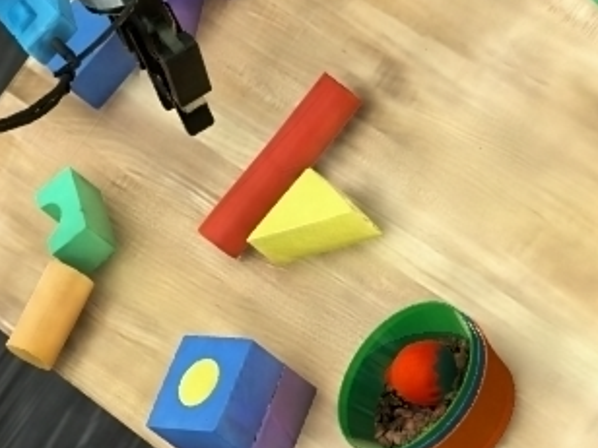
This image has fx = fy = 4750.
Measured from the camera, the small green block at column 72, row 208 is 3.7 m away.
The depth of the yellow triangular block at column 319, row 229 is 3.5 m.
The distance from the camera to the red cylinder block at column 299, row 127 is 3.6 m.
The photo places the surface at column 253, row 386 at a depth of 3.4 m.
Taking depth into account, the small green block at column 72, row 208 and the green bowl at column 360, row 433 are 0.5 m apart.
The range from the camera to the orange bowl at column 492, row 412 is 3.3 m.
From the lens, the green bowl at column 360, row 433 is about 3.3 m away.
